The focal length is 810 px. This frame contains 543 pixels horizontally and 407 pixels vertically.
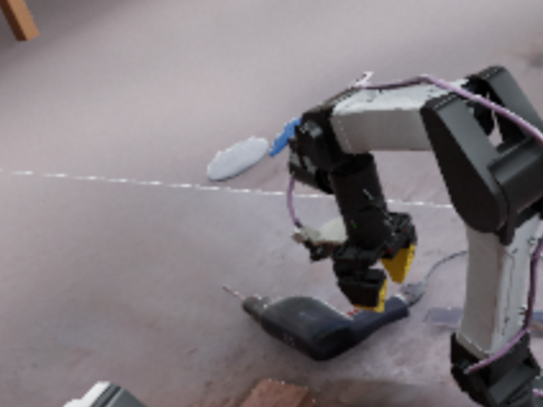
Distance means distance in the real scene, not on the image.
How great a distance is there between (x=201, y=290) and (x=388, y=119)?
29.22 inches

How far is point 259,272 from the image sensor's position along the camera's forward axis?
1.45 m

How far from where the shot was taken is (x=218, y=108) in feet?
7.71

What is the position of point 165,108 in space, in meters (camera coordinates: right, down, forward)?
(-0.300, -0.269, 2.471)

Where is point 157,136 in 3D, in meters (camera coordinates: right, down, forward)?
(-0.300, -0.175, 2.293)

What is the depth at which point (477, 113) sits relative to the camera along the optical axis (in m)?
0.73

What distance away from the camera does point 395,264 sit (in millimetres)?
1041

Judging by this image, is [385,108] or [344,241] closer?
[385,108]

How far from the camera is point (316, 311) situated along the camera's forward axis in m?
1.20

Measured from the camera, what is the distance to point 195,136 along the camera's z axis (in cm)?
221.5

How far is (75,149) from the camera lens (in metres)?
2.38

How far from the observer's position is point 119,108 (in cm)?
258.5

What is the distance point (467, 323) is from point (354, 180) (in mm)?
209

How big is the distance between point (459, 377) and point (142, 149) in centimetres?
150.8

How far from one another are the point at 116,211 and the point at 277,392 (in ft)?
2.79
